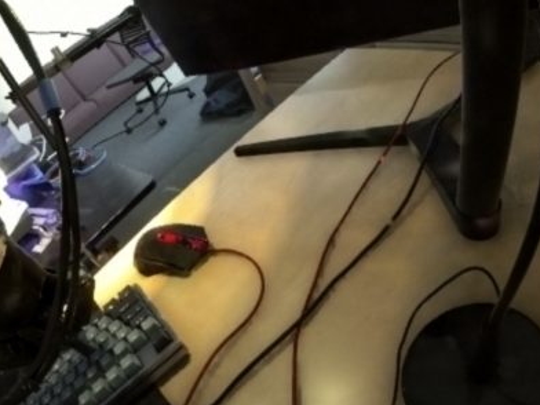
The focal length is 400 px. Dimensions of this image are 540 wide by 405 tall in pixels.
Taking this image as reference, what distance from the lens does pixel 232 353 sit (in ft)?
1.152

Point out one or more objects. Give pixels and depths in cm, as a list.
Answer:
- black mouse (164, 248): 45.3 cm

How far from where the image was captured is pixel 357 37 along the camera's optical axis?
0.450 meters

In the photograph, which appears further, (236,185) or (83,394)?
(236,185)

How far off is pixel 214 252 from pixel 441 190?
10.49 inches

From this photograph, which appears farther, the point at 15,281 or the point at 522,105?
the point at 522,105

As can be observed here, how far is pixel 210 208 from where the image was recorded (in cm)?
53.9

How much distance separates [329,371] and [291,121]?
1.402 ft

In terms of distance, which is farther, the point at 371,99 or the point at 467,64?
the point at 371,99

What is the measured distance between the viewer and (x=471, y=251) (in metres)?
0.337

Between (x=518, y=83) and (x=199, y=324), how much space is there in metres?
0.355

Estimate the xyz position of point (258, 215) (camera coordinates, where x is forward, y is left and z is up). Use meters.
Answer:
(0.489, 0.014, -0.016)

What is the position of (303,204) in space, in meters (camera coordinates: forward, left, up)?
(0.473, -0.040, -0.002)

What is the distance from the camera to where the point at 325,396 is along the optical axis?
0.946 feet

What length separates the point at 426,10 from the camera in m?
0.398

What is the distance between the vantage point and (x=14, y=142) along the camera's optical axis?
97.5 centimetres

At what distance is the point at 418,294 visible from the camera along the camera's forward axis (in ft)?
1.074

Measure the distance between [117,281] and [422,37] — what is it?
4.685ft
